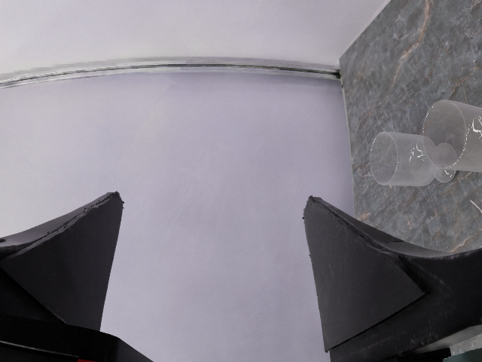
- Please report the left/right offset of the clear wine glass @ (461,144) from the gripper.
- Right by 277 millimeters
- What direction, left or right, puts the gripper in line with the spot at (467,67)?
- Right
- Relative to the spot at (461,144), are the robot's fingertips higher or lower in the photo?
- Lower
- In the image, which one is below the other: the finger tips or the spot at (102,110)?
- The finger tips
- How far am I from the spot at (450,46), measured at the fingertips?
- 436 millimeters
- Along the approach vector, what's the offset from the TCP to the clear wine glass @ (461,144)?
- 140 millimeters
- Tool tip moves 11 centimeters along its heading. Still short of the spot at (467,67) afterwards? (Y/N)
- Y
